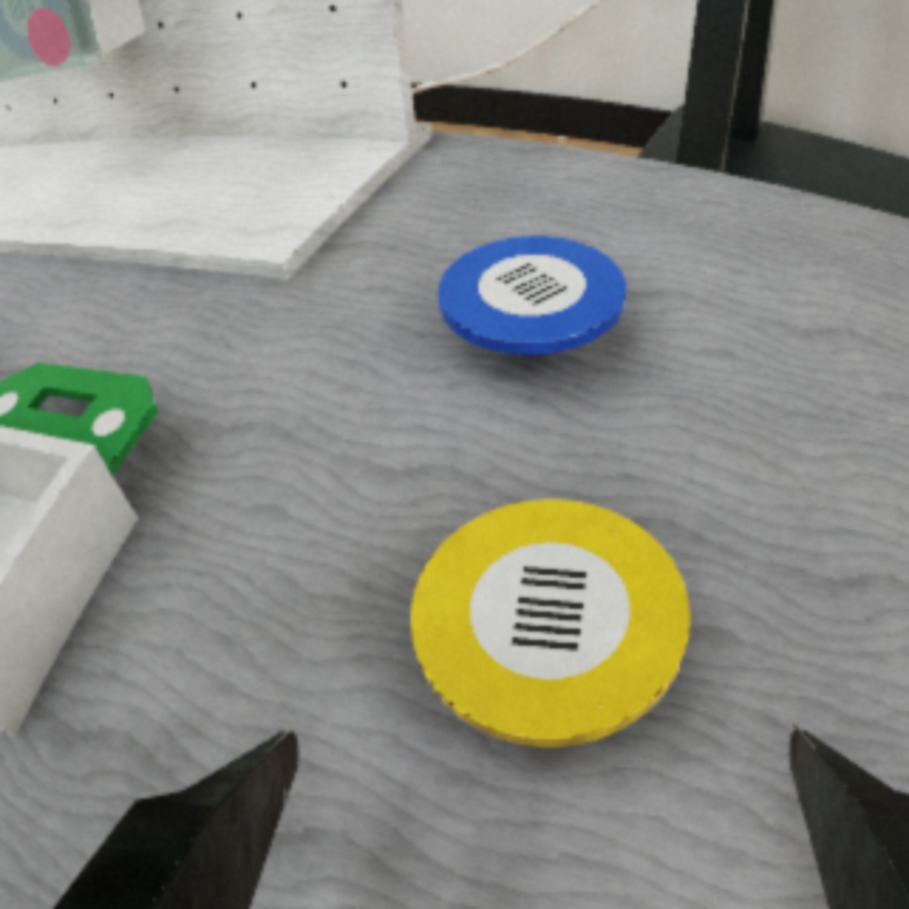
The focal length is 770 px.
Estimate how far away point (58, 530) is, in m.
0.17
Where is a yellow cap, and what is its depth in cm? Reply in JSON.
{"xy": [533, 593], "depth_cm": 16.6}
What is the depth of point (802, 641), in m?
0.18
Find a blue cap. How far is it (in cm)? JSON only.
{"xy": [579, 290], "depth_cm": 23.5}
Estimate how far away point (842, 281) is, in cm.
28.2
